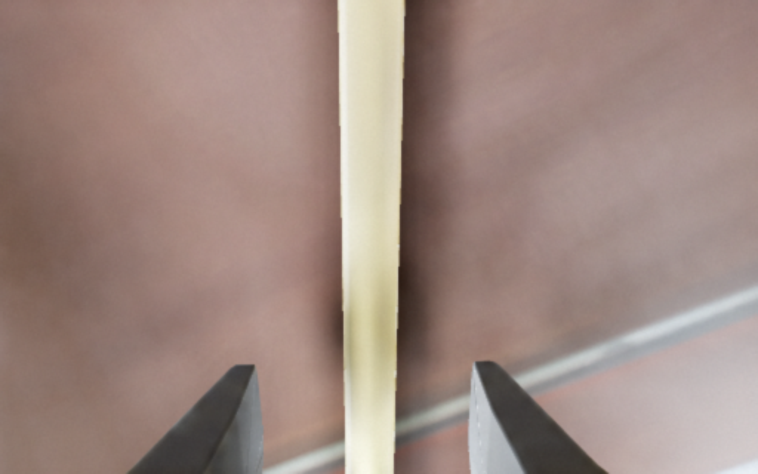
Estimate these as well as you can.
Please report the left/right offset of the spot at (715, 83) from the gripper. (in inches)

1.6 to the right

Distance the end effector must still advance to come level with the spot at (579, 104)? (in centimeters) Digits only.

0.6

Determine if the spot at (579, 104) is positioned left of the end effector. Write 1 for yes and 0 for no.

0

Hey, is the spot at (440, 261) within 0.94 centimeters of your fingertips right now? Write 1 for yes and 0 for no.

0

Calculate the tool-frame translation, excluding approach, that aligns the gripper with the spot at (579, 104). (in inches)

1.0 to the right, then 1.5 up

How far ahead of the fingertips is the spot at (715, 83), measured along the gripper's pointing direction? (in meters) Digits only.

0.006

